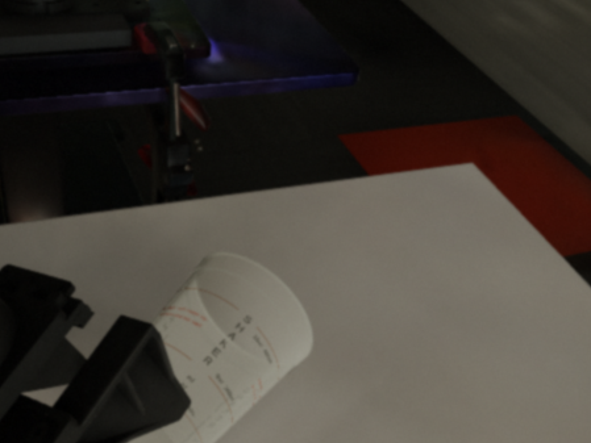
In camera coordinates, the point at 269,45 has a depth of 80.8cm.
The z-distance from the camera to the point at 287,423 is 49.4cm.
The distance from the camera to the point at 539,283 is 63.3cm.
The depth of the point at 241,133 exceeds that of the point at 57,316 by 182.4cm.
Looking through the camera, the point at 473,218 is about 69.5cm away.
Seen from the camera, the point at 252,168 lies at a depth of 202.5cm.
